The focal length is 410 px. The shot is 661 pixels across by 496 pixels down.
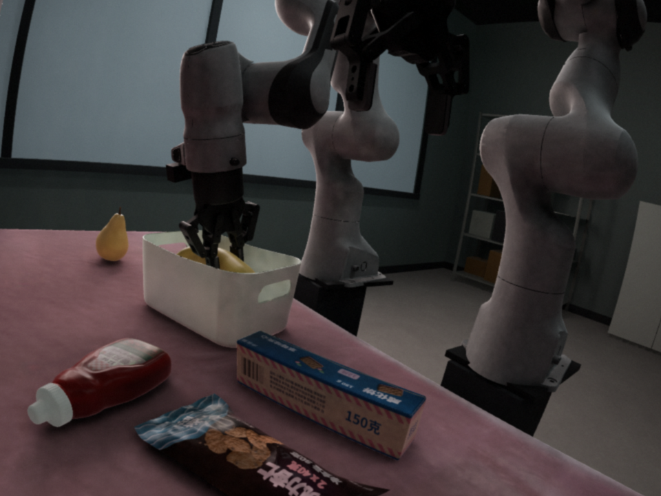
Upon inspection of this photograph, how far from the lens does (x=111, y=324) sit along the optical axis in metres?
0.52

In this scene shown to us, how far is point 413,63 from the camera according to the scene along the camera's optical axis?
337mm

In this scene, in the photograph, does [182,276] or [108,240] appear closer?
[182,276]

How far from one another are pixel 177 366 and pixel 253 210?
0.893 ft

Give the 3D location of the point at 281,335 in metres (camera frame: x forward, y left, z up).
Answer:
(0.608, 0.073, -0.133)

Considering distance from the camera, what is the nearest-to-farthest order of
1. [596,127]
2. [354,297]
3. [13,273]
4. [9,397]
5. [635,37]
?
[9,397] < [596,127] < [635,37] < [13,273] < [354,297]

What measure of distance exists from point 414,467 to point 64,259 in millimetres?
771

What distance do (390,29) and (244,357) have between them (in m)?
0.36

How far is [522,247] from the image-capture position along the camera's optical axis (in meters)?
0.53

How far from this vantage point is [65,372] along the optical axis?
31.9cm

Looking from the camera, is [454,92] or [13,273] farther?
[13,273]

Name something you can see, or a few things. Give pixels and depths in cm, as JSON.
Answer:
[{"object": "red ketchup bottle", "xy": [100, 369], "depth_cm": 34.2}, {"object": "white bin", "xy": [219, 304], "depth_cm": 51.2}, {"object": "blue cookie box", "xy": [348, 399], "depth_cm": 37.8}, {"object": "yellow pear", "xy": [113, 236], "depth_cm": 76.7}]

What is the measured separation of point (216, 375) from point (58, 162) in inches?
83.61

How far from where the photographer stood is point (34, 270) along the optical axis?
63.8cm

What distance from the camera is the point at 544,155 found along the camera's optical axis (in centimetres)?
49.8

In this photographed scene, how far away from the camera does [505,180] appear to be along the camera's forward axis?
556mm

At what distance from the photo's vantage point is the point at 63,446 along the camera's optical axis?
273mm

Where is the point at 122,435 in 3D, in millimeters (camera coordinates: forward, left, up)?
(315, 186, -174)
